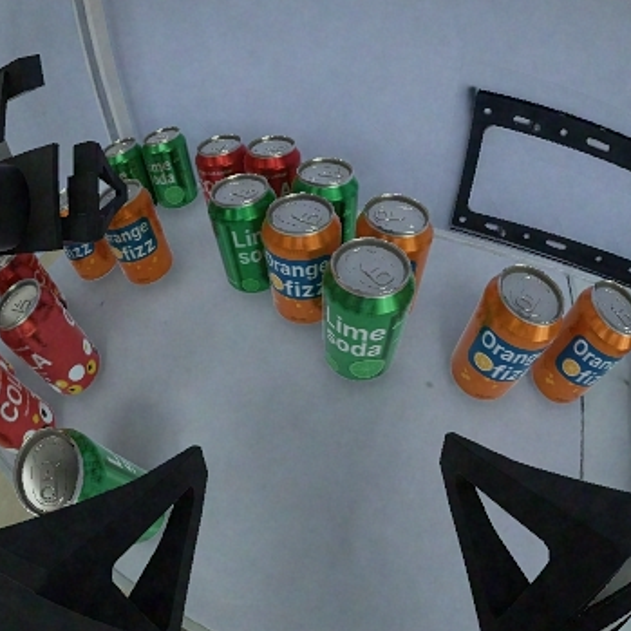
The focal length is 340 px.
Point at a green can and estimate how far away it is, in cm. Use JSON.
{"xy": [375, 270], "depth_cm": 22.7}
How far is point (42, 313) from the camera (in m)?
0.218
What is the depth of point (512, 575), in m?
0.061
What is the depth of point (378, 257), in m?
0.236
